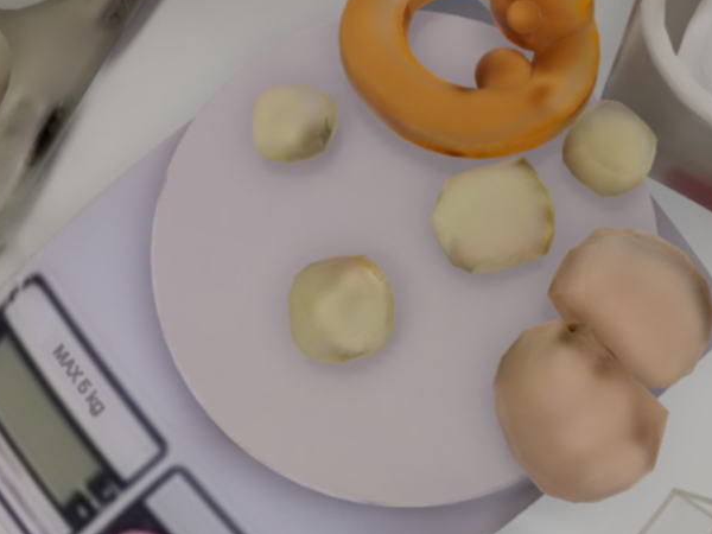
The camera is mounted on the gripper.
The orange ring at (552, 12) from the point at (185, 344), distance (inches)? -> 4.5
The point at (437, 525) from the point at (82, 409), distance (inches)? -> 3.8
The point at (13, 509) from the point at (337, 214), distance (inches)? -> 4.8
